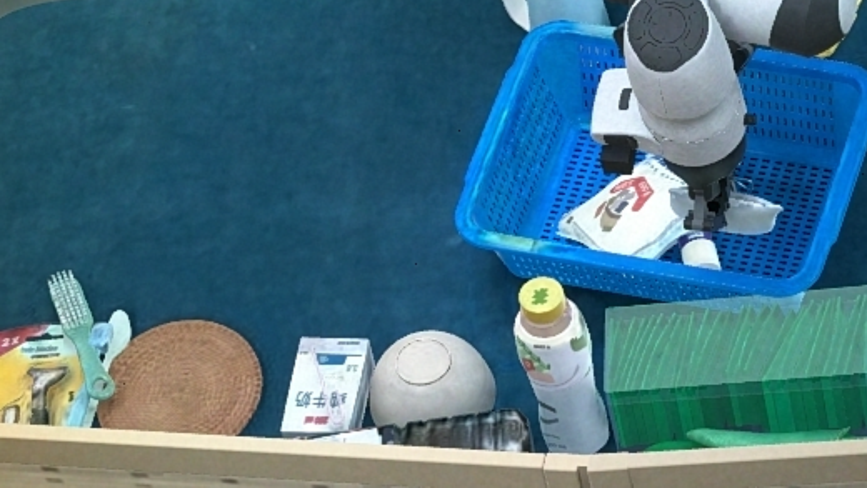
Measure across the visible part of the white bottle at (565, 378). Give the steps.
Actual size ≈ 5.5 cm
Endpoints: (533, 388), (593, 370)
Apparent size = √((593 - 533)² + (388 - 370)²) = 63 px
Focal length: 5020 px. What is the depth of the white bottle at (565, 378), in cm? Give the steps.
Depth = focal length · actual size / apparent size = 5020 · 5.5 / 63 = 438.3 cm
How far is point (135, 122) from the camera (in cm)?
483.0
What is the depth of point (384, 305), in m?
4.65
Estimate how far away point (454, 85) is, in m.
4.81
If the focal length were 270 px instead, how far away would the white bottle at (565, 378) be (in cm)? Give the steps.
Depth = focal length · actual size / apparent size = 270 · 5.5 / 63 = 23.6 cm
